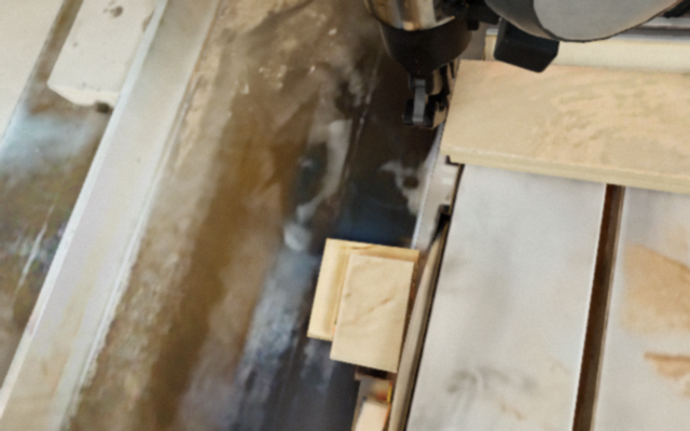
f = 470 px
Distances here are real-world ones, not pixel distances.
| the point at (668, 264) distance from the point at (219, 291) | 43.6 cm |
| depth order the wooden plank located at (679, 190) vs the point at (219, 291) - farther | the point at (219, 291) |
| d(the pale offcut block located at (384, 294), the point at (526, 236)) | 14.6 cm |
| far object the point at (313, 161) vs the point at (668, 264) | the point at (313, 161) |
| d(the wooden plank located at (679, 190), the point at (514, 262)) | 15.3 cm |
